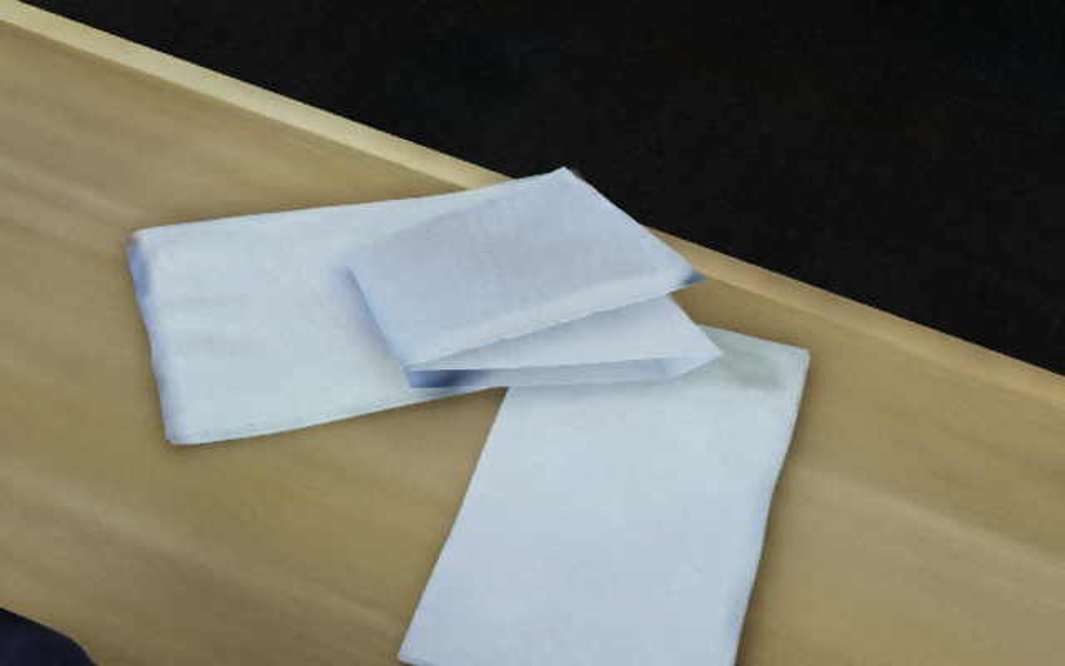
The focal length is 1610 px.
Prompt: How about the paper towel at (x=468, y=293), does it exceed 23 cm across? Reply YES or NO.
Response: NO

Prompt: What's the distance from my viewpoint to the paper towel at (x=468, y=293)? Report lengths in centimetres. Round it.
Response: Somewhere near 63 cm.

